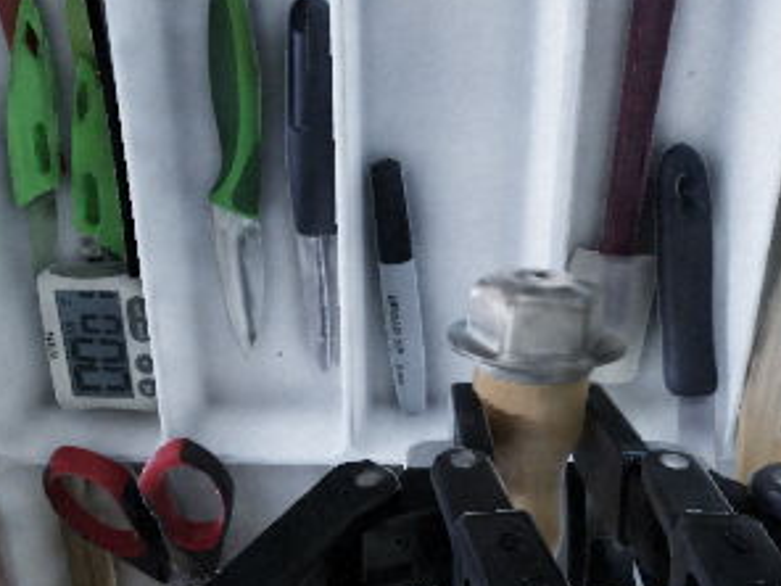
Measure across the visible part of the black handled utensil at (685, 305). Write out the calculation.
True size ≈ 2.5 cm
Opposite edges: (657, 306), (711, 305)
Size in pixels = sqrt((711 - 657)^2 + (306 - 305)^2) = 54 px
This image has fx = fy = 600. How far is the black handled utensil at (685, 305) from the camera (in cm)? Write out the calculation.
Depth = focal length * true size / size in pixels = 600 * 2.5 / 54 = 27.8 cm
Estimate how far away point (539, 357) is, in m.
0.135
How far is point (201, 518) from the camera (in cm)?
36.4
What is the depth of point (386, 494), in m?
0.105
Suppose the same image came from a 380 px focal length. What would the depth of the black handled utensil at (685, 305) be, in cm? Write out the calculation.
Depth = focal length * true size / size in pixels = 380 * 2.5 / 54 = 17.6 cm
